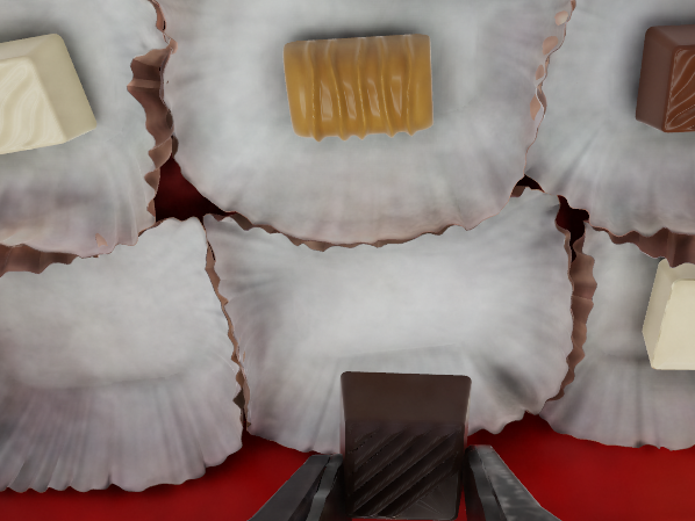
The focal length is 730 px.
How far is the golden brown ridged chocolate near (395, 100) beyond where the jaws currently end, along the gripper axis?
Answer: 5.5cm
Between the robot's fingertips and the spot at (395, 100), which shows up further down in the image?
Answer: the robot's fingertips
